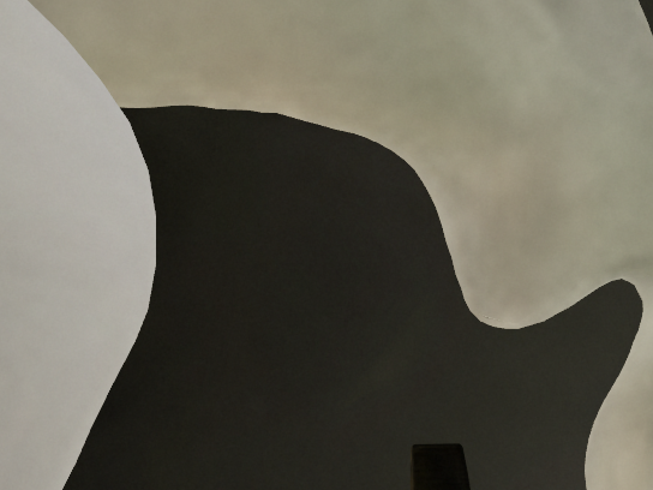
From where this photo was taken, how far away is pixel <508, 221>? A rough figure will do.
Answer: roughly 15 cm
I want to know how far pixel <629, 381> is from the camera. A rough figure will do.
Answer: roughly 14 cm
Tell me the distance from the viewpoint to pixel <586, 221>. A rough figure will do.
Answer: roughly 15 cm
How far from pixel <48, 111> is pixel <508, 221>? A rough figure will do.
Answer: roughly 10 cm
Give the depth of pixel <431, 322> relative to the camera. A rough figure will do.
Answer: roughly 46 cm
What distance separates pixel <345, 294> from the camera? A rough figure will do.
Answer: roughly 46 cm
